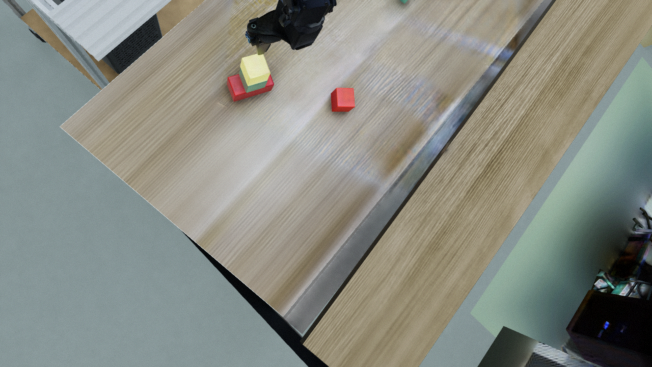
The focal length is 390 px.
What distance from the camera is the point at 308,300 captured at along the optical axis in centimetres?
58.2

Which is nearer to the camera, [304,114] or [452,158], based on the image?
[452,158]

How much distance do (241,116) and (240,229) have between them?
0.167 meters

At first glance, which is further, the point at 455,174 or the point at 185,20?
the point at 185,20

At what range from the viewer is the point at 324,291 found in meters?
0.590

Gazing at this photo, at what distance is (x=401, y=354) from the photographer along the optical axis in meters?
0.486

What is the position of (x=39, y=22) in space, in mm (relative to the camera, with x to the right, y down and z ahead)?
(-732, -413, 1004)

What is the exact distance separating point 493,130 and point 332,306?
32.8cm

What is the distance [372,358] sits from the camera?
0.475m

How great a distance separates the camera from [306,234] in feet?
1.971

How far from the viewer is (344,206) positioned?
2.039ft

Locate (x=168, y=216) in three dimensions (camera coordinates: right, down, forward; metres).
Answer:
(-0.220, 0.046, 0.547)

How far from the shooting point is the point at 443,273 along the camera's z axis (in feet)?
1.679

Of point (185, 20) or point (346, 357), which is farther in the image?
point (185, 20)

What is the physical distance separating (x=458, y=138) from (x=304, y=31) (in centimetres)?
25.9

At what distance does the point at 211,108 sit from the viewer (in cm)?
57.4

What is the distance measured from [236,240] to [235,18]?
0.335 meters

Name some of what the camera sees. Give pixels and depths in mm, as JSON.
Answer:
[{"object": "red rectangular block", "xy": [235, 89], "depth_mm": 557}, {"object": "red cube", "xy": [347, 102], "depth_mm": 604}, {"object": "yellow cube", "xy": [261, 72], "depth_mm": 506}]
